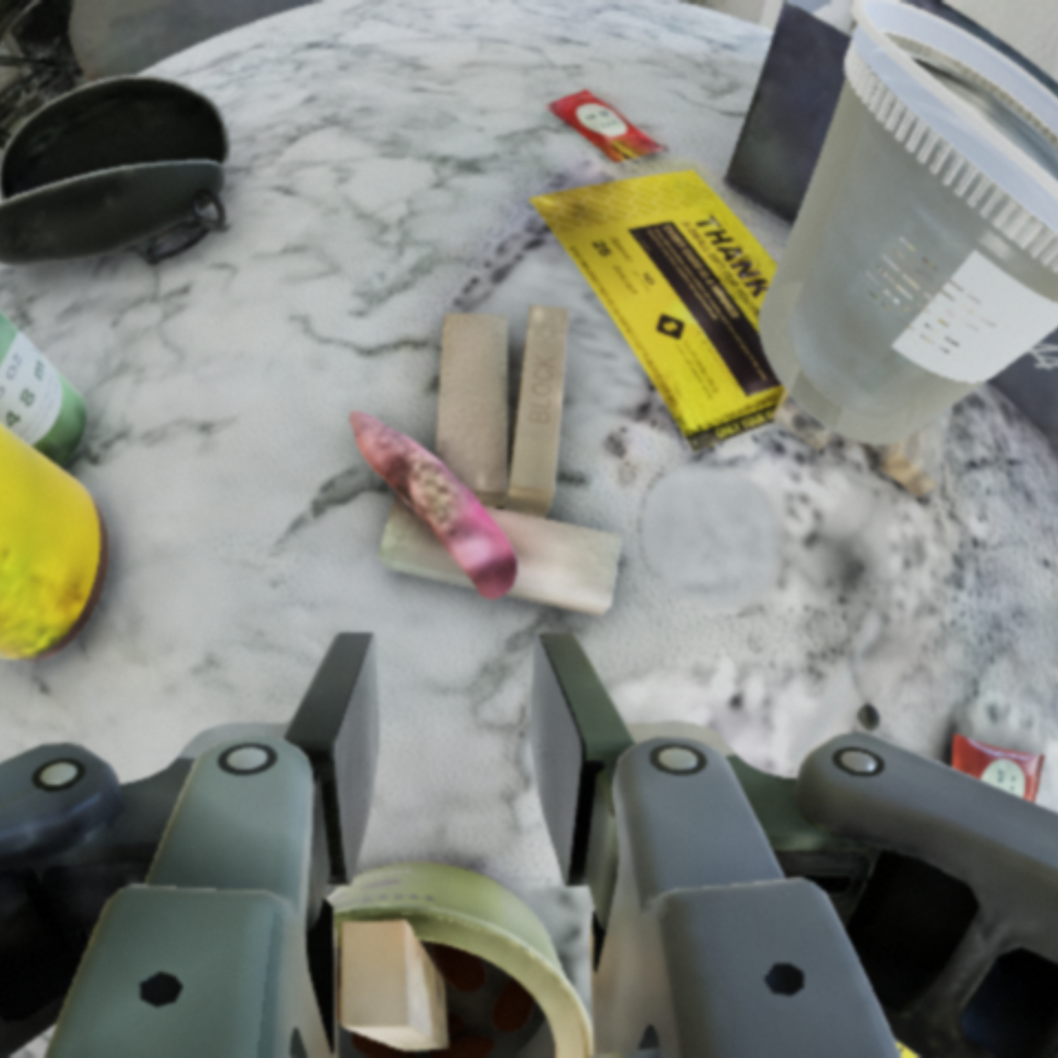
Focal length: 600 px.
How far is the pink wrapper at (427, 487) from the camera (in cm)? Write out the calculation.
Actual size ≈ 7.7 cm
Edges: (363, 412), (512, 586)
Apparent size = sqrt((512 - 363)^2 + (586 - 412)^2) = 229 px
Depth = focal length * actual size / apparent size = 600 * 7.7 / 229 = 20.2 cm
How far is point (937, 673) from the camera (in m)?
0.178
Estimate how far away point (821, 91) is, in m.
0.182
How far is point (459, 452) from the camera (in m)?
0.202
